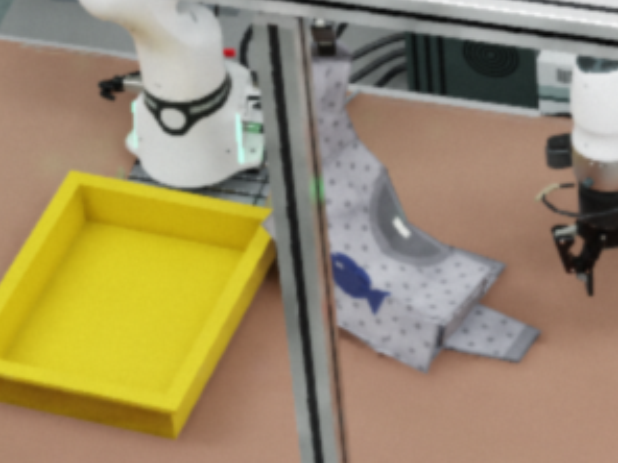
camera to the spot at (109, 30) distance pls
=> 17.9 ft
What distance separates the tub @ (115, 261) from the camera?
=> 15.1 ft
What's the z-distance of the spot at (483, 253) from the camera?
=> 15.0 ft
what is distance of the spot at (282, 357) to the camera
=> 14.6 ft
